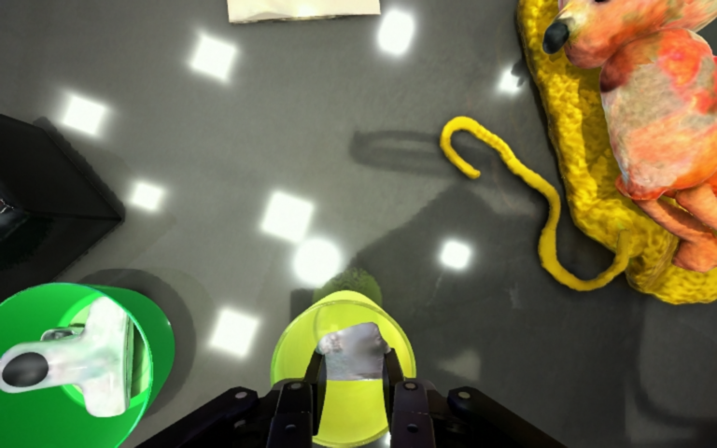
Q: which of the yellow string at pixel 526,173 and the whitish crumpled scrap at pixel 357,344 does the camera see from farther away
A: The yellow string
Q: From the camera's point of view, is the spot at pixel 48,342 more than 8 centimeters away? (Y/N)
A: Y
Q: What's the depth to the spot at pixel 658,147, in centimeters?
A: Approximately 16.5 centimeters
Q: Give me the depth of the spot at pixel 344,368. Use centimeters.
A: Approximately 14.9 centimeters
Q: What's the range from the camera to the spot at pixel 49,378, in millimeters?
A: Approximately 195 millimeters
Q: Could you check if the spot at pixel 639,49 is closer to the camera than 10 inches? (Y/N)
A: Y
